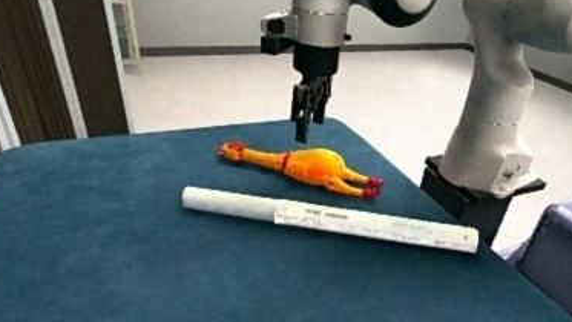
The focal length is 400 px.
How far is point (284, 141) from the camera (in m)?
0.904
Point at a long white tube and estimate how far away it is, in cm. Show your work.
Pixel: (460, 235)
Edge pixels: (182, 196), (478, 241)
Apparent size = sqrt((478 - 182)**2 + (241 - 196)**2) = 299 px
True size ~ 47.9 cm
Distance from the camera = focal length * true size / apparent size = 400 * 47.9 / 299 = 64.1 cm
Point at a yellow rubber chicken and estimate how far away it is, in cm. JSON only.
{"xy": [305, 164], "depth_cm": 74.2}
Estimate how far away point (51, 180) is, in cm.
68.1
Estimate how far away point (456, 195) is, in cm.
81.6
